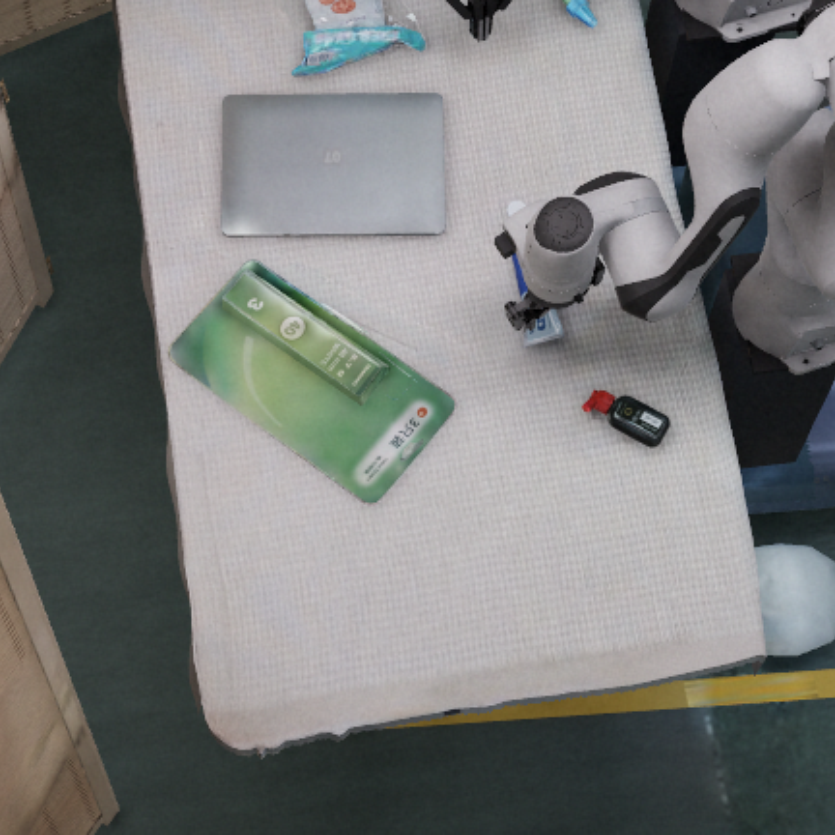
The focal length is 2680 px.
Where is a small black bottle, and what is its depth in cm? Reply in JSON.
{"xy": [650, 426], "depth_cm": 350.1}
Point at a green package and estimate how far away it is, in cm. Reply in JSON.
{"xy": [372, 389], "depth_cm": 354.9}
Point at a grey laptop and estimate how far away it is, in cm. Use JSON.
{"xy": [346, 178], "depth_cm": 365.3}
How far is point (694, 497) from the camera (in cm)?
349.4
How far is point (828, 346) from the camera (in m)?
3.548
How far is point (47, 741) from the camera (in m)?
3.481
